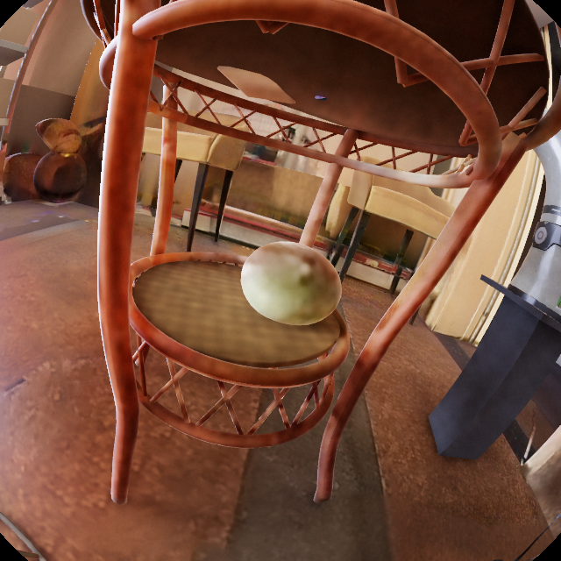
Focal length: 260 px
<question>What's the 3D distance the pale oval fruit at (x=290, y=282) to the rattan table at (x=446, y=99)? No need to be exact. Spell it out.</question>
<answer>nine inches</answer>
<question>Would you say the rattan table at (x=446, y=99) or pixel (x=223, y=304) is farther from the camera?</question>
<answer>pixel (x=223, y=304)</answer>
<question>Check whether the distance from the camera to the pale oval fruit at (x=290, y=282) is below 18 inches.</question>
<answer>yes</answer>
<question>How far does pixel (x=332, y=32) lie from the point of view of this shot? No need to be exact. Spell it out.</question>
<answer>five inches</answer>
